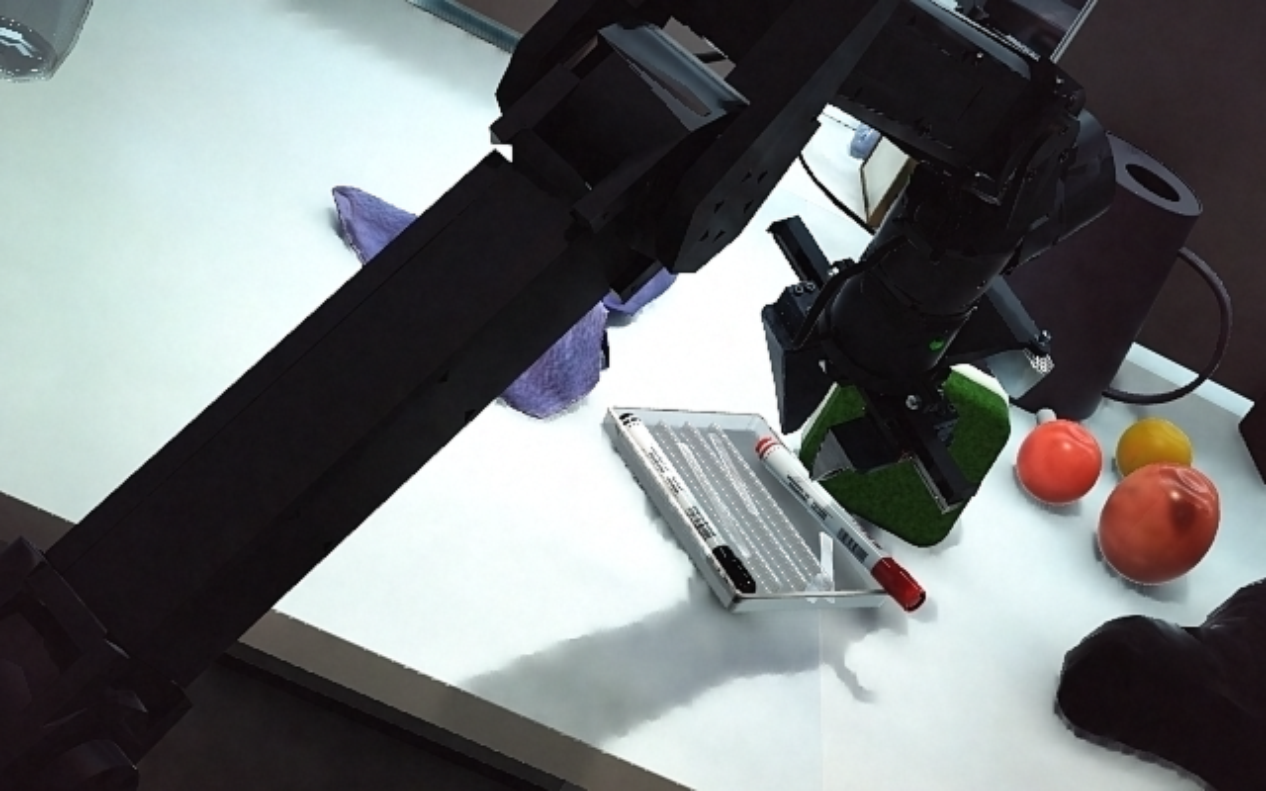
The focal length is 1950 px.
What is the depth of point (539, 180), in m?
0.598
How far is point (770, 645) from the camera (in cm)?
100.1
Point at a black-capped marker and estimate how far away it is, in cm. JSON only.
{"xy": [699, 521], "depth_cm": 102.9}
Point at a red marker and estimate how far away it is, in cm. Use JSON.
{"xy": [851, 536], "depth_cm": 108.1}
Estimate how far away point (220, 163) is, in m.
1.123
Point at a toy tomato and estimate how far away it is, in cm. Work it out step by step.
Pixel: (1138, 521)
Edge pixels: (1113, 568), (1203, 478)
Size in the image = √((1203 - 1113)² + (568 - 478)²) = 127 px
True size ≈ 8.0 cm
Depth = focal length · true size / size in the image = 1950 · 8.0 / 127 = 122.8 cm
